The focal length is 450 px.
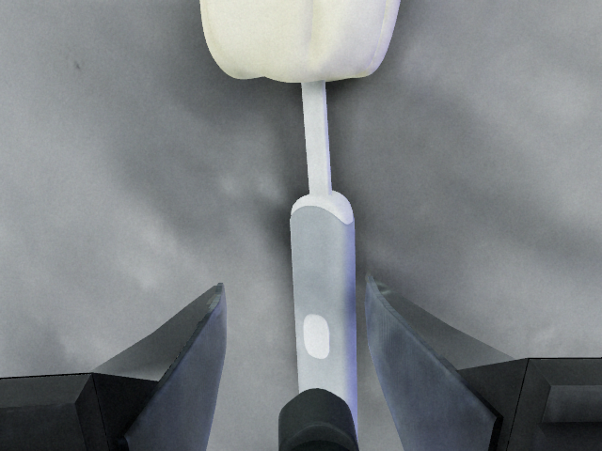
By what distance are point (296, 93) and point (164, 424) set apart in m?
0.104

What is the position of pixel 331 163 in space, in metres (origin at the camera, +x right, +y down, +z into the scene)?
(0.010, -0.020, 0.146)

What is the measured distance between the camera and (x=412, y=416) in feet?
0.327

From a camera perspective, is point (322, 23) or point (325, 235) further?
point (325, 235)

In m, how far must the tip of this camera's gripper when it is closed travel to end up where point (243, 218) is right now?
0.040

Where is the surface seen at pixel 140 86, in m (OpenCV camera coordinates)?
(-0.060, -0.051, 0.168)

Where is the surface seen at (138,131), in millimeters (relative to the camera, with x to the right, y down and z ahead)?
(-62, -36, 173)

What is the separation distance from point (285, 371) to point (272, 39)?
118 mm

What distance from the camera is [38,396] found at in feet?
0.183

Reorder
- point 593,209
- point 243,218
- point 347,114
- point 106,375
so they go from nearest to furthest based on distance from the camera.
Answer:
point 106,375
point 593,209
point 347,114
point 243,218

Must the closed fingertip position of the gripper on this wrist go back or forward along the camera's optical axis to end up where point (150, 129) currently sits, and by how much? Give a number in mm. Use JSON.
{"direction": "forward", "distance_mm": 33}

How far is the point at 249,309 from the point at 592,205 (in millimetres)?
114

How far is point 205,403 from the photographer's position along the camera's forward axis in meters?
0.105

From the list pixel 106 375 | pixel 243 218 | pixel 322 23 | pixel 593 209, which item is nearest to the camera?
pixel 106 375

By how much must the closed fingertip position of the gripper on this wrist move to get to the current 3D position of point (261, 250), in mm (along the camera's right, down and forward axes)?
(-12, -13, 25)

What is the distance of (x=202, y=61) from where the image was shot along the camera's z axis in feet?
0.513

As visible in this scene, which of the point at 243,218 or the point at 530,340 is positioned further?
the point at 243,218

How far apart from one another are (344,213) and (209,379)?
5.6 cm

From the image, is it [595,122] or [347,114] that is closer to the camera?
[595,122]

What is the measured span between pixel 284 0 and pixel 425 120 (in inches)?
2.24

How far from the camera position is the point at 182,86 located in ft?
0.529

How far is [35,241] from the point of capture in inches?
8.16

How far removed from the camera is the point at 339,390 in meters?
0.139

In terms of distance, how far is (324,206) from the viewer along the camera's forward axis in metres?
0.126

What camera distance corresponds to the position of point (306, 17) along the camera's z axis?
9.7 centimetres

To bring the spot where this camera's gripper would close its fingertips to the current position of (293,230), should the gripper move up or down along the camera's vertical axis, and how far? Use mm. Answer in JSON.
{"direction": "up", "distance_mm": 20}

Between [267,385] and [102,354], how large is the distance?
8.4 centimetres
